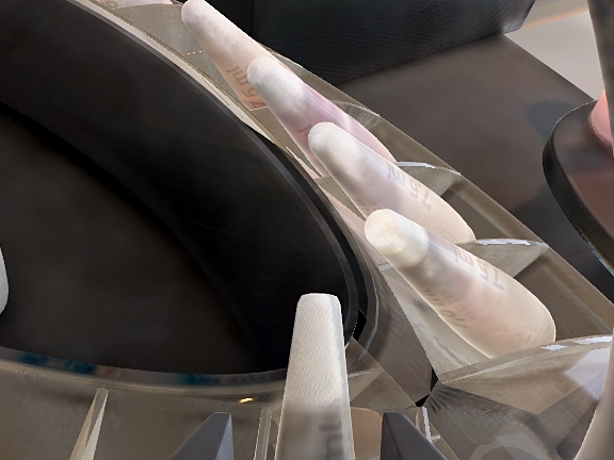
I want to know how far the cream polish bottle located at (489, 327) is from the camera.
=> 192 millimeters from the camera.
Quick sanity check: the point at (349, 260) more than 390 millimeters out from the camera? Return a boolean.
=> True
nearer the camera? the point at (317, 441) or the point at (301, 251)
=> The point at (317, 441) is closer.
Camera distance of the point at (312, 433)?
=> I'd estimate 140 millimeters.
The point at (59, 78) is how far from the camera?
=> Its depth is about 259 millimeters.
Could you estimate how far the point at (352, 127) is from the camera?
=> The point at (352, 127) sits about 229 millimeters away.
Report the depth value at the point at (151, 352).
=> 206 millimeters.
